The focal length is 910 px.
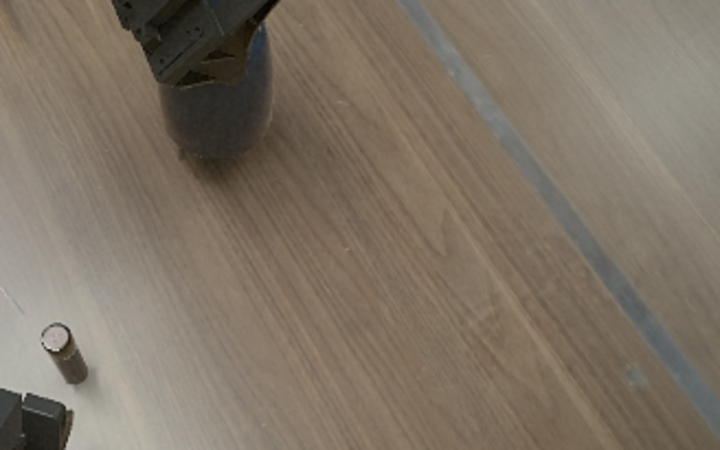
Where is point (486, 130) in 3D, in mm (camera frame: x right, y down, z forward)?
(101, -76, 746)

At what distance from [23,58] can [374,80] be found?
0.946 ft

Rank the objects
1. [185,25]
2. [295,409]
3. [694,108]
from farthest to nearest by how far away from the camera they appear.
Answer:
1. [694,108]
2. [295,409]
3. [185,25]

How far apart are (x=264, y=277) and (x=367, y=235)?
0.085 metres

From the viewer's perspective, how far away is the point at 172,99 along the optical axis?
0.624 m

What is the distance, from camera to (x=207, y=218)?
682 mm

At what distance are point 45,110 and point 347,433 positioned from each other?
1.130 feet

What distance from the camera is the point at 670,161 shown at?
75.4cm

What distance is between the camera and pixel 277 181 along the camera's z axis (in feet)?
2.307

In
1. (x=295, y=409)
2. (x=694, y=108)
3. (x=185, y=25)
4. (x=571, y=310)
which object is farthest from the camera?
(x=694, y=108)

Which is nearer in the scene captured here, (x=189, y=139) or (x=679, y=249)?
(x=189, y=139)

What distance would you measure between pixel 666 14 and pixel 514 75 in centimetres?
15.8

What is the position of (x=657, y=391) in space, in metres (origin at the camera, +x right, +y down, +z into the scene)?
(0.209, 0.118, 0.666)

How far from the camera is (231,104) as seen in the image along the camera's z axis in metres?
0.616

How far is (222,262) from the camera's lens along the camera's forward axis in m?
0.668

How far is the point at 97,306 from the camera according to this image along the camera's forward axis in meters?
0.641

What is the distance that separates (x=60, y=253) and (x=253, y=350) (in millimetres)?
160

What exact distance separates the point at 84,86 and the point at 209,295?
0.208 m

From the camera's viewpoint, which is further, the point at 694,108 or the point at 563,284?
the point at 694,108

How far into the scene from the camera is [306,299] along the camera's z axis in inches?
26.11

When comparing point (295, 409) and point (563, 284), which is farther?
point (563, 284)

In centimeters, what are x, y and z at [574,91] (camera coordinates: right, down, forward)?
(17.6, -11.1, 77.4)

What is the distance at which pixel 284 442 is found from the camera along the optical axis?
616 millimetres
